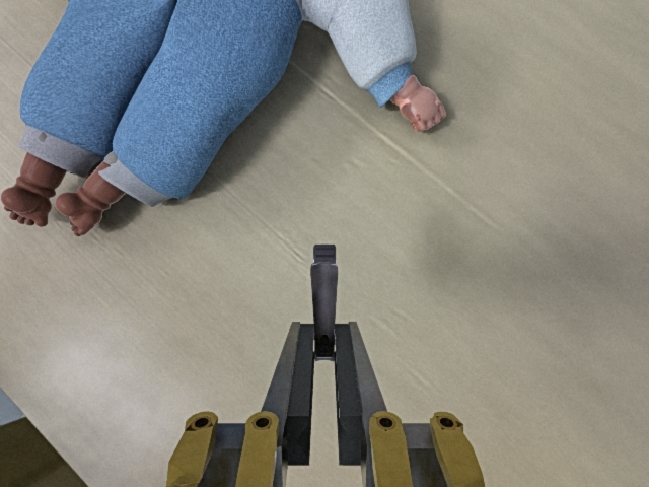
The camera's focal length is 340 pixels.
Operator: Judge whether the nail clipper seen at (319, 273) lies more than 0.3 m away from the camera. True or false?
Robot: False.
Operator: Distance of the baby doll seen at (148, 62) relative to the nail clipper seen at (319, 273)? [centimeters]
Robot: 26.7 cm.
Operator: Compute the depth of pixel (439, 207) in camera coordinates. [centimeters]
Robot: 33.4 cm.
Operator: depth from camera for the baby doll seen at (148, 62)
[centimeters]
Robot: 29.7 cm.
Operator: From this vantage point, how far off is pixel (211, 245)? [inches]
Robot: 12.8 in.
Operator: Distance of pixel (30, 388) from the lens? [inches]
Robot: 11.7 in.
